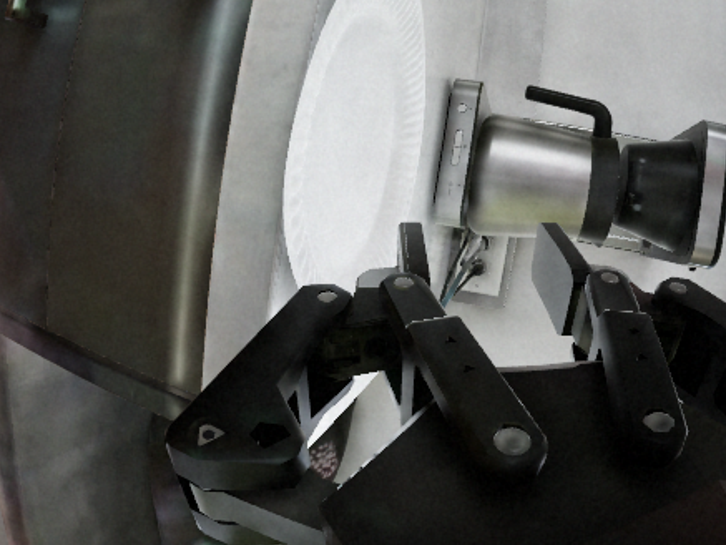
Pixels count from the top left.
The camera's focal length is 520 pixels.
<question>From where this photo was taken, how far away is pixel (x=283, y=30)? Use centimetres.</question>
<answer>21.6 centimetres.</answer>
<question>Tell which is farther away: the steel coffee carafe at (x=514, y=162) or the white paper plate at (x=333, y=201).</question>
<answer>The steel coffee carafe.</answer>
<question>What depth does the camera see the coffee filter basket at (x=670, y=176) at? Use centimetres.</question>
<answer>50.9 centimetres.</answer>
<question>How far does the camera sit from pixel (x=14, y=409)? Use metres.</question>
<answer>0.501 metres.</answer>
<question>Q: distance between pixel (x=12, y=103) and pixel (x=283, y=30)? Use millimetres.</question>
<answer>243 millimetres.</answer>
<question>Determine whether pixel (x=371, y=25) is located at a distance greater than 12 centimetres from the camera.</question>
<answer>Yes.</answer>
